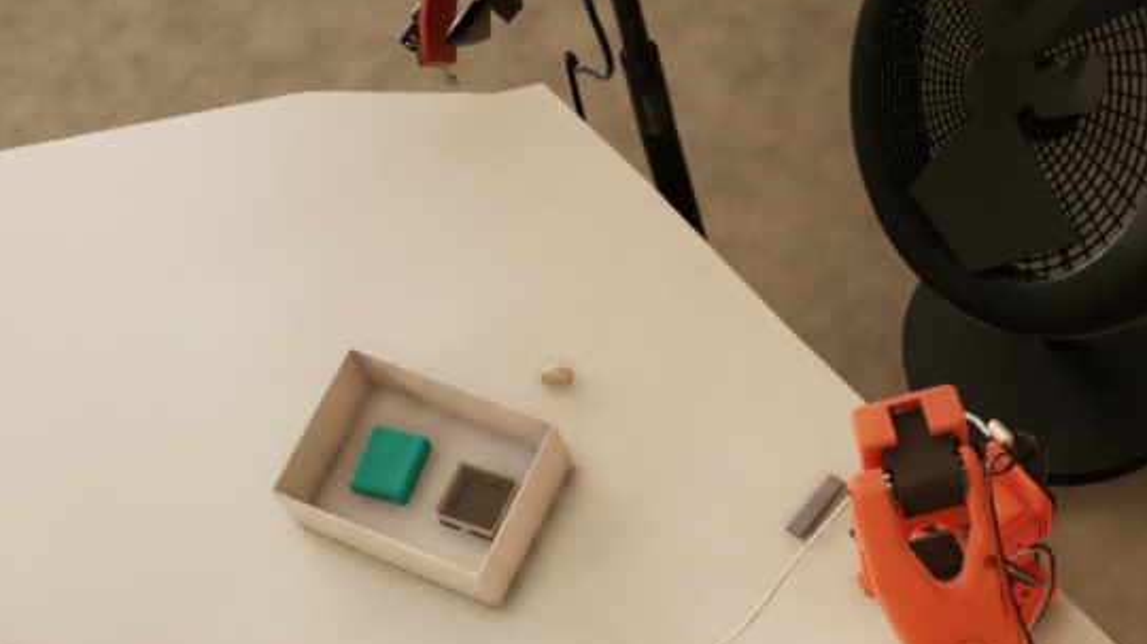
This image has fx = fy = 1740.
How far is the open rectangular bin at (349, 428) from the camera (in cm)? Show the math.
True size ≈ 16.9 cm
Edges: (308, 424), (541, 523)
Size in the image = √((541 − 308)² + (523 − 424)²) = 253 px
Distance from the camera = focal length × true size ÷ size in the image = 1740 × 16.9 ÷ 253 = 116.2 cm
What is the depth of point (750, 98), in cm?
219.3
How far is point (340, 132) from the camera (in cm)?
131.5
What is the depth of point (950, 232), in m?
1.498
